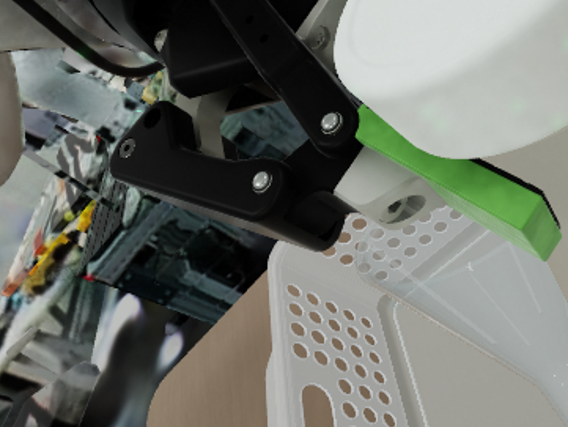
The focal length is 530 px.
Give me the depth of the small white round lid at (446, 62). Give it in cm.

I'd say 6.0 cm.

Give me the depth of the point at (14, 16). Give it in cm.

I'd say 19.2 cm.

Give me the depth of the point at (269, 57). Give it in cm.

I'd say 11.9 cm.

